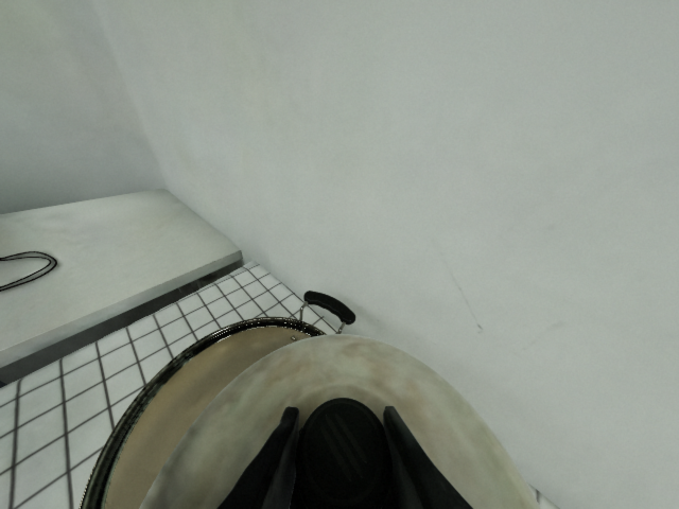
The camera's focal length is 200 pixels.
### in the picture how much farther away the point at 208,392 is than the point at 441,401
about 6.1 inches

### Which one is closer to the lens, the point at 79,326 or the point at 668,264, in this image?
the point at 668,264

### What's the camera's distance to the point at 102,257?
about 20.0 inches

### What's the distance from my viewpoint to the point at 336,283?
about 14.1 inches

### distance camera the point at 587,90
about 4.7 inches

